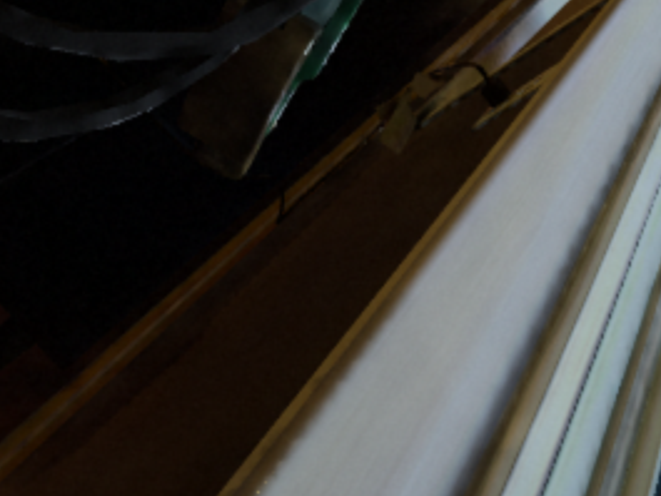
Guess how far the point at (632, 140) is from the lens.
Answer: Somewhere near 765 millimeters.
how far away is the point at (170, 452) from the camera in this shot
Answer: It's about 673 millimeters away.
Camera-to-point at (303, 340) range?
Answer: 704 millimeters.
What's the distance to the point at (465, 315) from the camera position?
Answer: The camera is 494 millimeters from the point at (465, 315).
